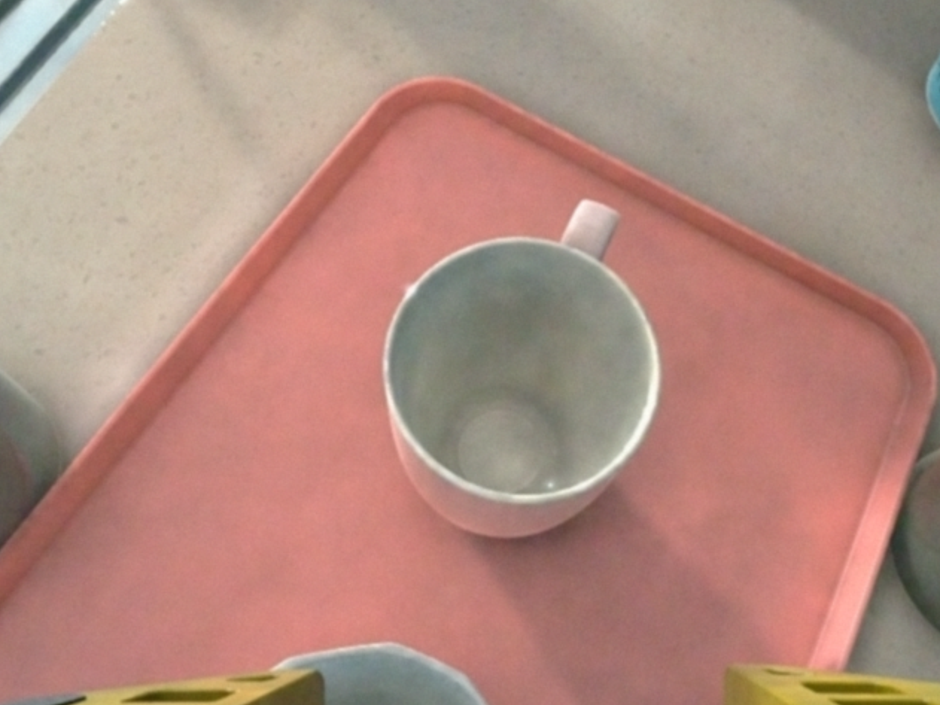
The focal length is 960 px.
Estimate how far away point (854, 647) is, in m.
0.352
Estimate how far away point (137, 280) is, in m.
0.384
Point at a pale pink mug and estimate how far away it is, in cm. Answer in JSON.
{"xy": [517, 421], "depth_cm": 36.5}
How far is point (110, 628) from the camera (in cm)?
32.1
